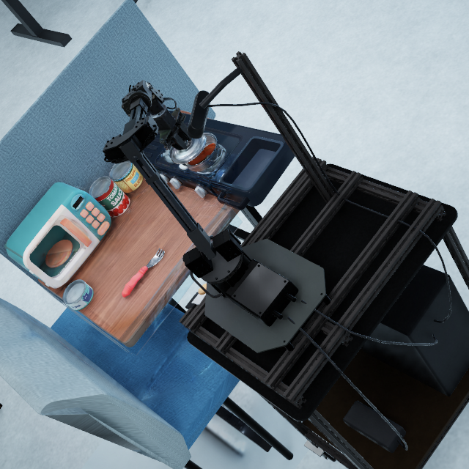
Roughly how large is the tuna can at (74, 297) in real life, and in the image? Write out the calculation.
True size ~ 6.4 cm
Edge pixels: (68, 305), (87, 284)
Apparent size = sqrt((87 - 68)**2 + (305 - 284)**2) = 28 px
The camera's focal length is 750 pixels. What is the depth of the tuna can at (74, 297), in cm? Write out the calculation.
Distance = focal length * true size / apparent size = 750 * 6.4 / 28 = 171.4 cm
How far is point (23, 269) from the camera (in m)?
1.86
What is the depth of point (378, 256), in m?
1.44
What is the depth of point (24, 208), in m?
1.81
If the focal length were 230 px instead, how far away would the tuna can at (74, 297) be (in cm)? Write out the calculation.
Distance = focal length * true size / apparent size = 230 * 6.4 / 28 = 52.6 cm
